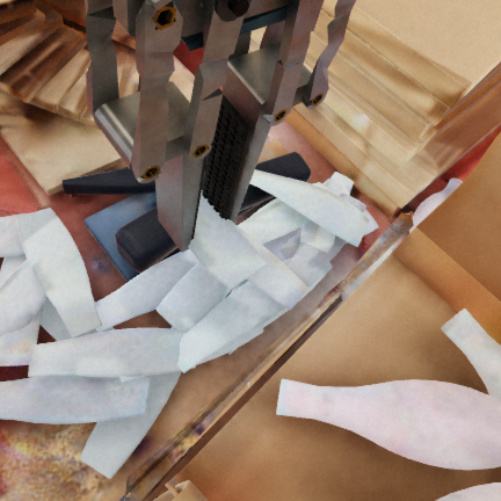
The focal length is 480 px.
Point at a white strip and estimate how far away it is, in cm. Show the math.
Position in the image: (222, 255)
Edge pixels: (199, 261), (236, 225)
Apparent size = sqrt((236 - 199)**2 + (261 - 225)**2) = 52 px
Real size ~ 2.6 cm
Depth = focal length * real size / apparent size = 480 * 2.6 / 52 = 24.0 cm
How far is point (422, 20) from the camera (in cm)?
31.7
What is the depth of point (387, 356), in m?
0.223
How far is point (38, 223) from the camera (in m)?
0.269
